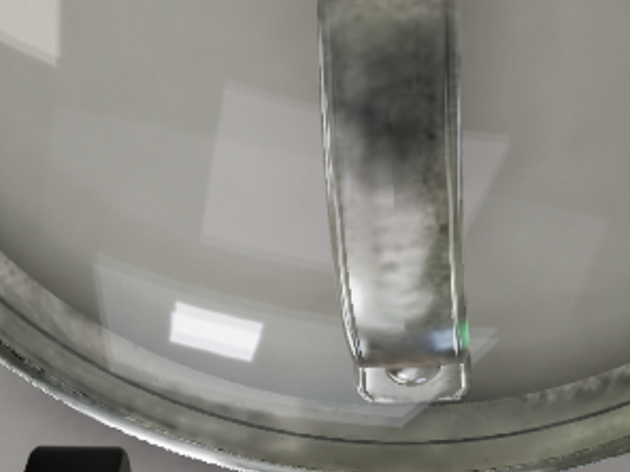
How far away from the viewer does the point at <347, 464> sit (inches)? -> The depth is 9.3 inches.
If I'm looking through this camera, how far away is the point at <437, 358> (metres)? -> About 0.174 metres from the camera.
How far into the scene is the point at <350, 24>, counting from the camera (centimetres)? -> The depth is 14.5 centimetres.
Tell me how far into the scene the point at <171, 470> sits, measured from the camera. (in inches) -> The camera is 9.9 inches from the point at <171, 470>.
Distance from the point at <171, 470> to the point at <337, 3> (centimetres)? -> Just about 12.8 centimetres.
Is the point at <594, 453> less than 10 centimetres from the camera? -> nope
